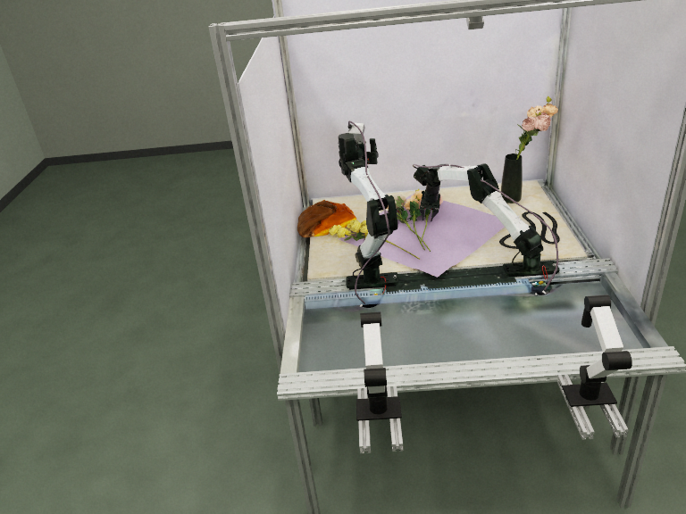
The vector from the pink peony spray at (530, 124) to the point at (361, 7) has a length of 0.9 m.
The vector from the point at (560, 224) to the point at (254, 175) has a length of 1.4 m.
The vector from the point at (412, 76) to the point at (565, 276) has a length of 1.1 m.
The vector from the point at (299, 230) to the point at (331, 261) has a length of 0.3 m.
